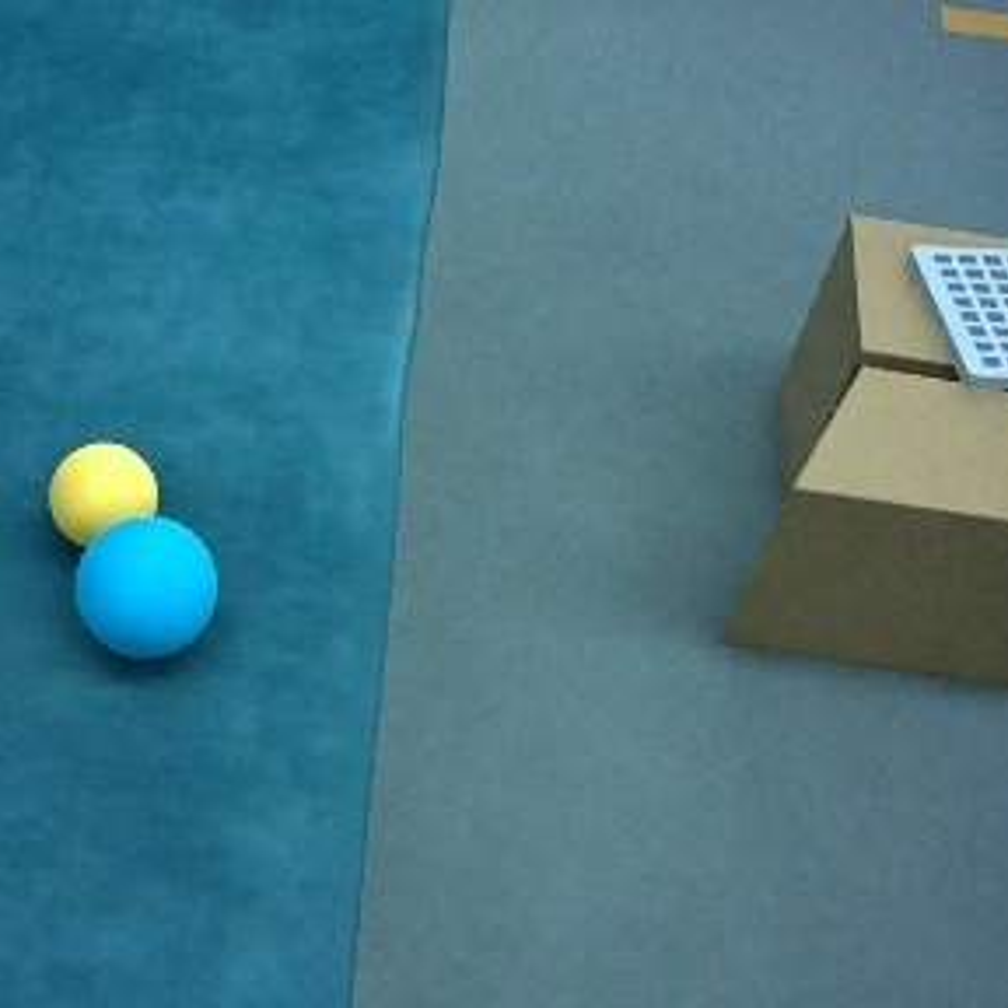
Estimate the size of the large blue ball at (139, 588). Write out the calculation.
Actual size: about 6.1 cm
Endpoints: (77, 588), (217, 588)
Apparent size = 217 - 77 = 140 px
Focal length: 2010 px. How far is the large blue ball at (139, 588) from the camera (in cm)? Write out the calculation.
Distance from the camera = focal length * actual size / apparent size = 2010 * 6.1 / 140 = 87.6 cm
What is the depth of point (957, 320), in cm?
164.2
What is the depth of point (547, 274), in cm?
199.4
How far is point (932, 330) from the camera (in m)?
1.655
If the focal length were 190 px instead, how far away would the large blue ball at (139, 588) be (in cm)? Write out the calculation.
Distance from the camera = focal length * actual size / apparent size = 190 * 6.1 / 140 = 8.3 cm
